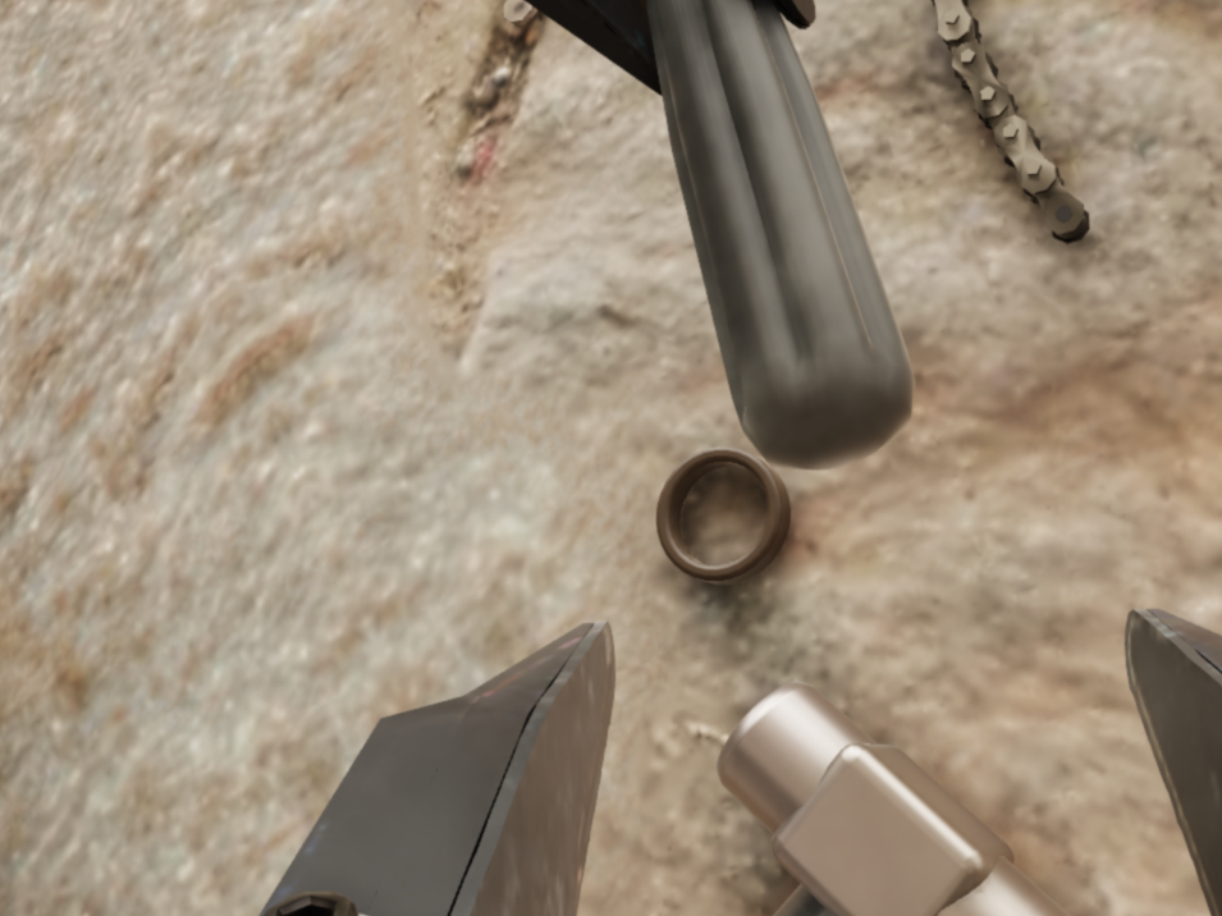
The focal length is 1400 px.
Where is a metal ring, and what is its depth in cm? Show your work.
Position in the image: (690, 477)
Endpoints: (696, 578), (750, 453)
Size in pixels = √((750 - 696)² + (578 - 453)²) = 136 px
Actual size ≈ 3.1 cm
Distance = focal length × actual size / size in pixels = 1400 × 3.1 / 136 = 31.9 cm
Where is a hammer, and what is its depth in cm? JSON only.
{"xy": [843, 842], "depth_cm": 27.6}
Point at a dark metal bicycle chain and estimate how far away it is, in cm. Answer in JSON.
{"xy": [970, 67], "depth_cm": 31.8}
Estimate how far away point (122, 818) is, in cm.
40.0
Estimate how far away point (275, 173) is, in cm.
42.3
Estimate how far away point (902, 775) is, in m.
0.280
